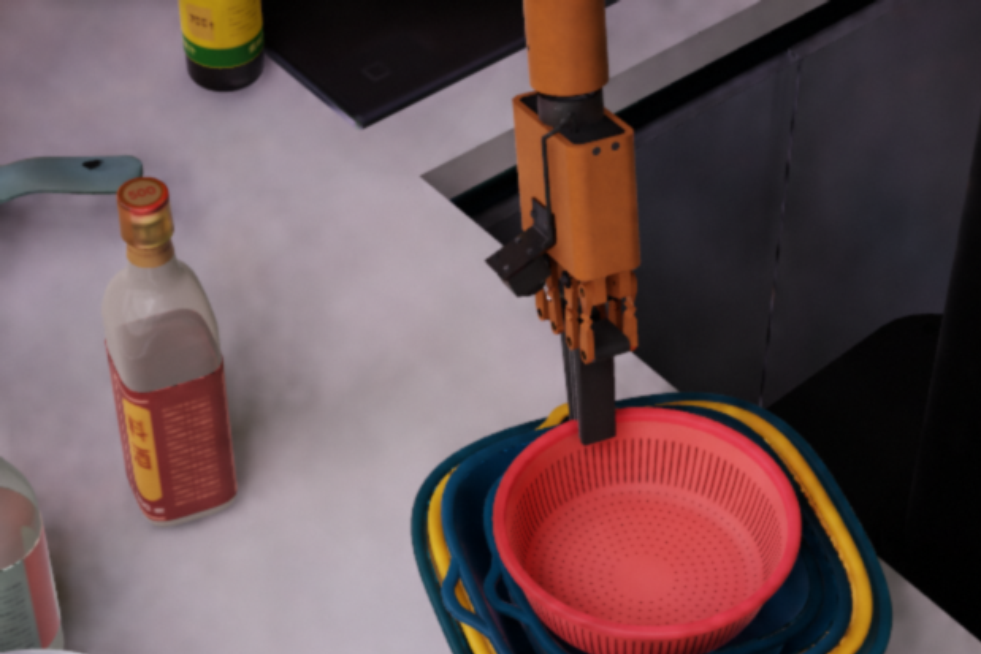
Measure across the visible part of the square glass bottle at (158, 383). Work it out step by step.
True size ≈ 7.2 cm
Edge pixels: (112, 391), (224, 373)
Apparent size = √((224 − 112)² + (391 − 373)²) = 113 px
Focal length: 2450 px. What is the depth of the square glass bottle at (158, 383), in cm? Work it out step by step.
Depth = focal length × true size / apparent size = 2450 × 7.2 / 113 = 156.1 cm
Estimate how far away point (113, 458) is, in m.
1.583
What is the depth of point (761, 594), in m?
1.339
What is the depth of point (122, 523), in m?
1.544
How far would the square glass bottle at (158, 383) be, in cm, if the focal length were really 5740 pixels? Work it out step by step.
Depth = focal length × true size / apparent size = 5740 × 7.2 / 113 = 365.7 cm
